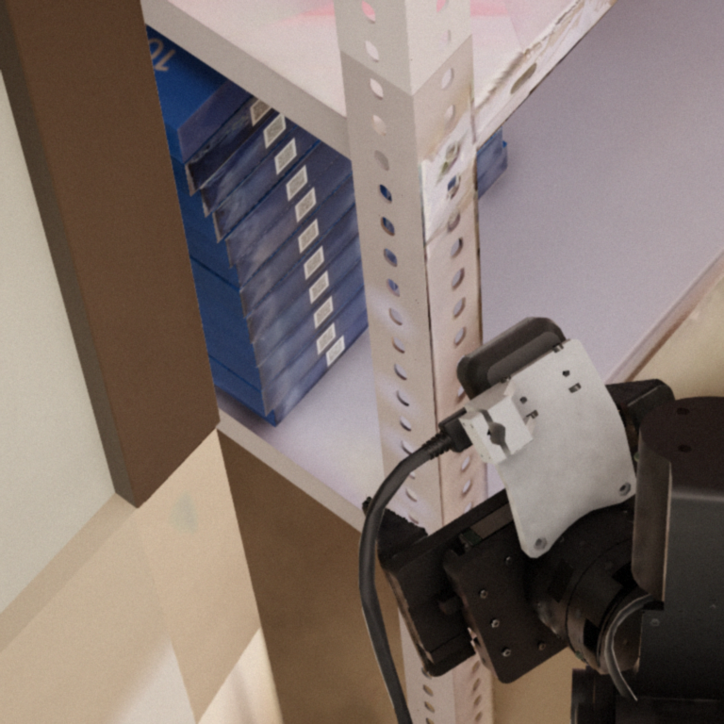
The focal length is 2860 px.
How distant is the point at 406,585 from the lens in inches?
43.80

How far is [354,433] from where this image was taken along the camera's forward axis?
1500mm

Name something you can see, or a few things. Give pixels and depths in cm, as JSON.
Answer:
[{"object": "shelf post", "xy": [415, 136], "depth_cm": 110.8}, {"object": "carton", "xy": [356, 300], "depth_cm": 148.7}]

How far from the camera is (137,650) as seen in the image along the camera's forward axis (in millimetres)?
1056

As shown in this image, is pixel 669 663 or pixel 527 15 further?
pixel 527 15

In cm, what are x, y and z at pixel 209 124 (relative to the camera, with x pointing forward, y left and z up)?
(123.9, 6.6, 10.3)

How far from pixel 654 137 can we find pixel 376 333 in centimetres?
35.5

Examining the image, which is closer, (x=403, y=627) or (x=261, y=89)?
(x=261, y=89)

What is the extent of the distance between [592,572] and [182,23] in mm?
293

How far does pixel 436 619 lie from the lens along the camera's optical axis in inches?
44.50

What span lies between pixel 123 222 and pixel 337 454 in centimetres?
65.4

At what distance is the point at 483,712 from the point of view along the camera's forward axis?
167.2cm

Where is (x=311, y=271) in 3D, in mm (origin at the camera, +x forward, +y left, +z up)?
(1417, 25, 45)

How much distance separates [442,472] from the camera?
1364 millimetres

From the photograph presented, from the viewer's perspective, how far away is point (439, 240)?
119.1cm

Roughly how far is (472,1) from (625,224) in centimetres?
40.1

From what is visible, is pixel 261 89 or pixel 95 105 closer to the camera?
pixel 95 105

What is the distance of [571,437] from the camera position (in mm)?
1091
